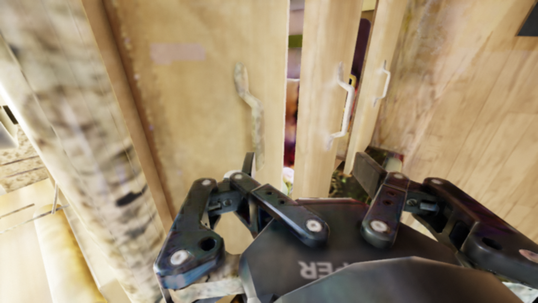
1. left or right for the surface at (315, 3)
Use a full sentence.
To line up with the surface at (315, 3), the gripper must shift right.
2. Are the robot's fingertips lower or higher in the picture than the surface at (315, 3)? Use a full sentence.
The robot's fingertips are lower in the picture.
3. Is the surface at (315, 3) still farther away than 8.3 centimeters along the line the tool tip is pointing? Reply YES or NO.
NO
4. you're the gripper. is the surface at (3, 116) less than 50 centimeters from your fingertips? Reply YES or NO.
YES
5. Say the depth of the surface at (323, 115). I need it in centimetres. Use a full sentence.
The z-distance from the camera to the surface at (323, 115) is 24.6 centimeters.
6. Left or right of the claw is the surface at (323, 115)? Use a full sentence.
Relative to my fingers, the surface at (323, 115) is on my right.
